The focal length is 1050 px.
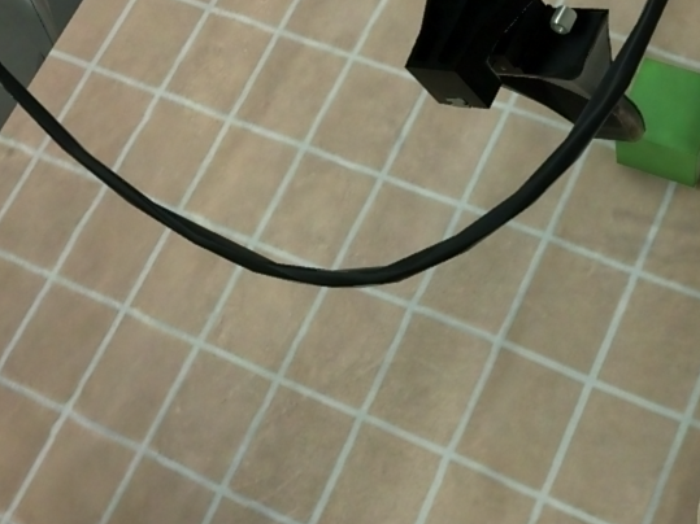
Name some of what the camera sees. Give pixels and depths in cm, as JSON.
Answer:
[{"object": "green cube", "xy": [695, 96], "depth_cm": 39.0}]

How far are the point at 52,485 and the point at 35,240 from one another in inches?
4.31

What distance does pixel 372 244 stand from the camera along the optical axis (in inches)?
17.39

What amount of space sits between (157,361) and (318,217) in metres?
0.09

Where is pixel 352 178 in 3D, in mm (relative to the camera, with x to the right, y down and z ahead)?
(2, -36, 454)

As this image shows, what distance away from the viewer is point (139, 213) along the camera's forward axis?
47.6 cm

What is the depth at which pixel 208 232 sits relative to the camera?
280 millimetres

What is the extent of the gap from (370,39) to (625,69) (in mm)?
270

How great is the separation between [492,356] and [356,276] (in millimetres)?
166

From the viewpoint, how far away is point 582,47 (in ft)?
0.93

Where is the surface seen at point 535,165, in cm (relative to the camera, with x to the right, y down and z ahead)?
(7.8, -4.1, 43.2)

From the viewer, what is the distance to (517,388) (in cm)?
40.3

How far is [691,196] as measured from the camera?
1.351 feet

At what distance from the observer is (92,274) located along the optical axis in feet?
1.55

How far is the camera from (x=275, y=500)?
0.42 meters
